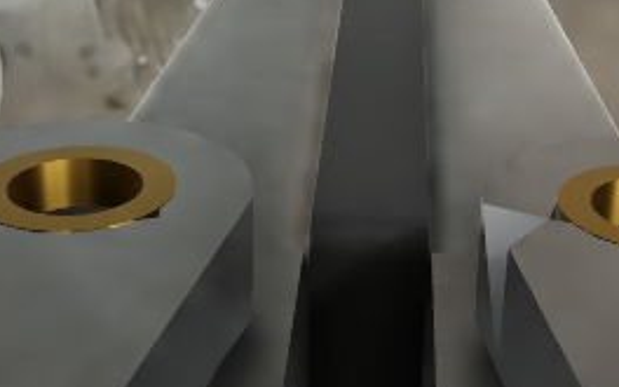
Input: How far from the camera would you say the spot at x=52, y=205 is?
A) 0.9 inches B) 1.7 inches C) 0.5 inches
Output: B
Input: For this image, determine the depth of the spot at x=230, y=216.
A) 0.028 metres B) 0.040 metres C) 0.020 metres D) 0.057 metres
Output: B
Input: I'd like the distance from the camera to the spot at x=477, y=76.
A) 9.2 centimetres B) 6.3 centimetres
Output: B
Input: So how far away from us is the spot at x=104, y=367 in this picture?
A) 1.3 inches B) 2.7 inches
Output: A
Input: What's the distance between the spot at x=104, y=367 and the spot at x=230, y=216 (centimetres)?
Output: 0.8 centimetres.
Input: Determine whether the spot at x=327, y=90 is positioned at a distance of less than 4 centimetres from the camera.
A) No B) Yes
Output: A
